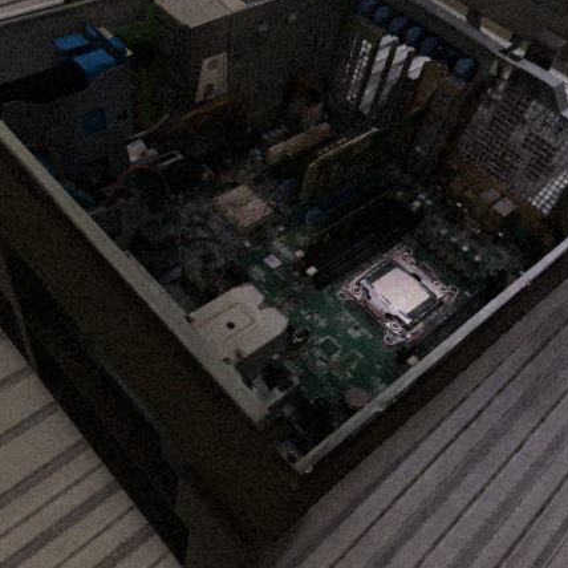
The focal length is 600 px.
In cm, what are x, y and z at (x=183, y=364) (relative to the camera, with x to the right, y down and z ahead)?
(-5.0, 4.0, 29.6)

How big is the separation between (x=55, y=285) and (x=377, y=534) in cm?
28.6

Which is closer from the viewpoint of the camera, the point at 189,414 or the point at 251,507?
the point at 251,507

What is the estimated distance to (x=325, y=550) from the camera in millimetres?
417

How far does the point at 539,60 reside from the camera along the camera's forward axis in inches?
25.72

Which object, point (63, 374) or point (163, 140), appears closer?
point (63, 374)

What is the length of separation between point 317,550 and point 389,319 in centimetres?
20.3

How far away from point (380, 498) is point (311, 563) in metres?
0.07

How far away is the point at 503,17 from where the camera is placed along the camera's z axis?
0.71 metres

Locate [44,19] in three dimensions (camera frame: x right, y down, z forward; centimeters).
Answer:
(-18.8, -20.7, 47.3)

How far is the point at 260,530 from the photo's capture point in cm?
25.2

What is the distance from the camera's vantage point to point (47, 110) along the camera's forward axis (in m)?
0.44

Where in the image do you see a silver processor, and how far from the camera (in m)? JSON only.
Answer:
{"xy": [396, 293], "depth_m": 0.541}

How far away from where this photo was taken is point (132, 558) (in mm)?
389

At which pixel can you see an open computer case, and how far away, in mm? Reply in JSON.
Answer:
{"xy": [222, 349], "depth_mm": 385}

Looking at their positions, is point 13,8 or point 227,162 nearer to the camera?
point 227,162

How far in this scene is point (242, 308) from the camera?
40.7 cm

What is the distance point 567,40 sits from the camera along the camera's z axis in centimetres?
67.2

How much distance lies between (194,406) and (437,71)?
0.44 meters
